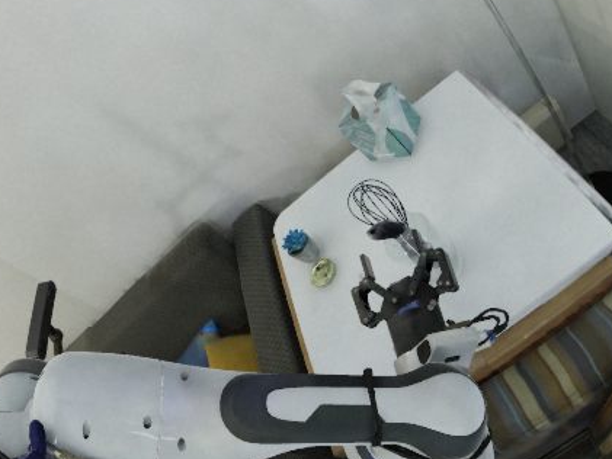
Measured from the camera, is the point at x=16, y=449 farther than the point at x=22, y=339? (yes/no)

No.

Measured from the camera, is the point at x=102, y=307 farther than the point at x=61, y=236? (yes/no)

Yes.

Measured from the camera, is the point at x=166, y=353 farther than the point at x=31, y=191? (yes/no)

Yes.

